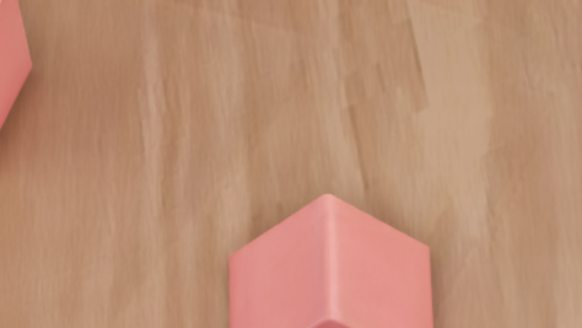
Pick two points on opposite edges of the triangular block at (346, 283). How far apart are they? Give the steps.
Actual size ≈ 3.9 cm
Opposite edges: (229, 289), (430, 280)
Size in pixels = √((430 − 229)² + (289 − 280)²) = 201 px
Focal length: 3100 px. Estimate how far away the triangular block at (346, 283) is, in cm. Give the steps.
Depth = focal length × actual size / size in pixels = 3100 × 3.9 / 201 = 60.1 cm
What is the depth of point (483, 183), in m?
0.613
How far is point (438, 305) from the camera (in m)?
0.598
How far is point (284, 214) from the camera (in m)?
0.613
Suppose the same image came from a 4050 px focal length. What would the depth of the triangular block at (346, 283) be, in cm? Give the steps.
Depth = focal length × actual size / size in pixels = 4050 × 3.9 / 201 = 78.6 cm
